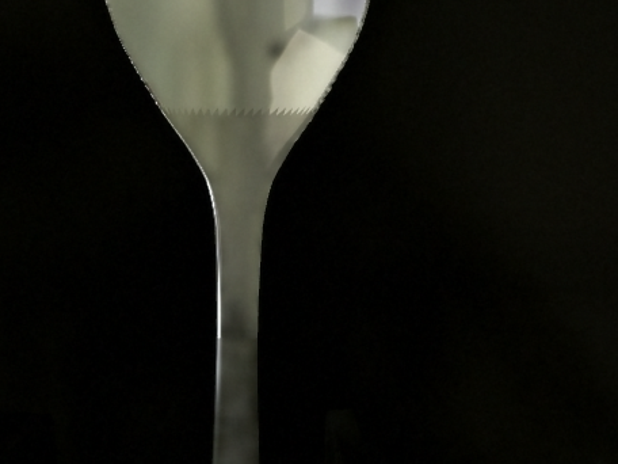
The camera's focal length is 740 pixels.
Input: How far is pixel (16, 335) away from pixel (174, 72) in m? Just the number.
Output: 0.040
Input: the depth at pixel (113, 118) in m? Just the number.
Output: 0.093
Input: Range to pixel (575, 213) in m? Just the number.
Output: 0.099
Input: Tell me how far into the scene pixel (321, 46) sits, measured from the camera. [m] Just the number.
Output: 0.089
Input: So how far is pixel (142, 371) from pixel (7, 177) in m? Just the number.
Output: 0.031
